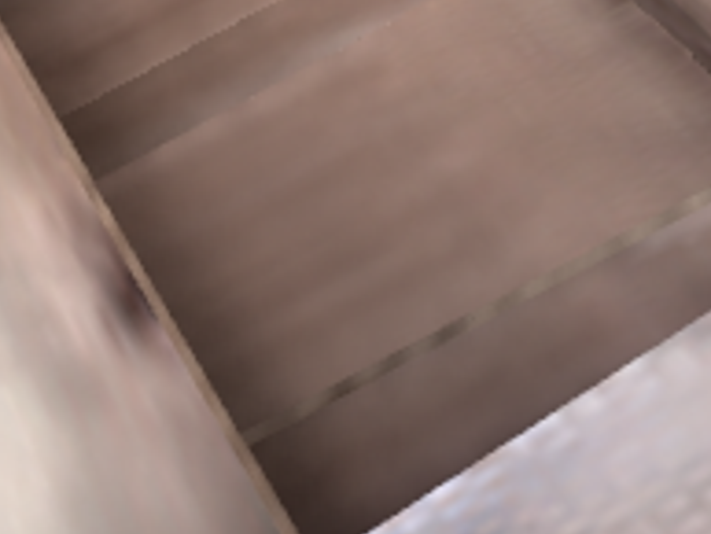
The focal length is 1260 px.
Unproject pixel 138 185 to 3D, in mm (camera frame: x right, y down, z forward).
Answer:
(-32, -12, 185)

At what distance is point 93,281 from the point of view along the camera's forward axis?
0.142 meters

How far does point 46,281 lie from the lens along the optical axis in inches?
5.66

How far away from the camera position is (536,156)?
0.552 ft

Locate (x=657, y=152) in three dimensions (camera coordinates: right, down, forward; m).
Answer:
(0.037, -0.014, 0.163)

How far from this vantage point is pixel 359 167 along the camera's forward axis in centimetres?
17.5

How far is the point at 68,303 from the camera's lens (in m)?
0.141

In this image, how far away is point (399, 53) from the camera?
0.610 ft

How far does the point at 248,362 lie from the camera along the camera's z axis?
0.527ft

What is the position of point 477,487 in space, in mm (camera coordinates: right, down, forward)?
(9, 16, 94)

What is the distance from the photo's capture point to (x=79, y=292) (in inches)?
5.56

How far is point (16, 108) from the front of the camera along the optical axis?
16.4cm
